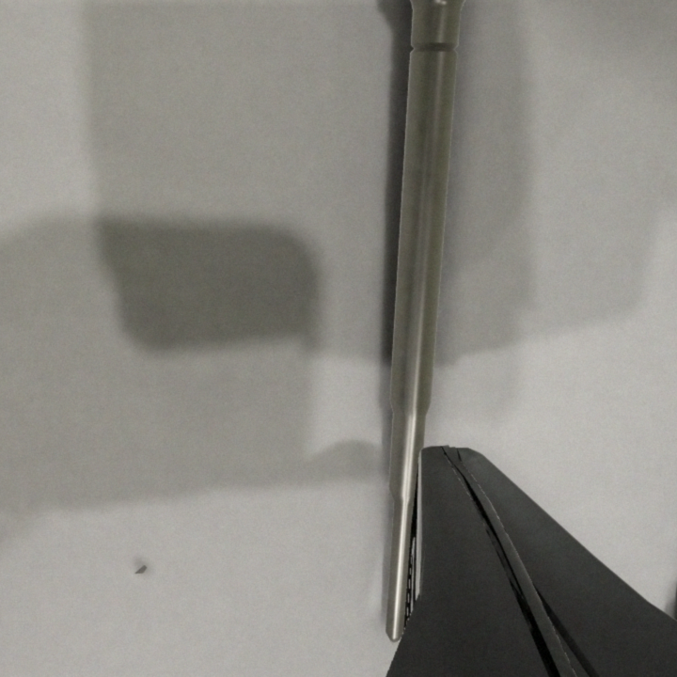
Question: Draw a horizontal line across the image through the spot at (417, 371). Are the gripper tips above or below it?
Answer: Below

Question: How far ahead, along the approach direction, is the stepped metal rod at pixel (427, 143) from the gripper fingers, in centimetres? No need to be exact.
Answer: 3

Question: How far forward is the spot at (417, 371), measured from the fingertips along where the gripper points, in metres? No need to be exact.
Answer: 0.02

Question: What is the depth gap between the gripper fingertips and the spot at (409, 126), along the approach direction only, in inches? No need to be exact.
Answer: 1

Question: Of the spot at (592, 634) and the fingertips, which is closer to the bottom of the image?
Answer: The spot at (592, 634)

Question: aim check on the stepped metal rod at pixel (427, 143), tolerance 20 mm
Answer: No

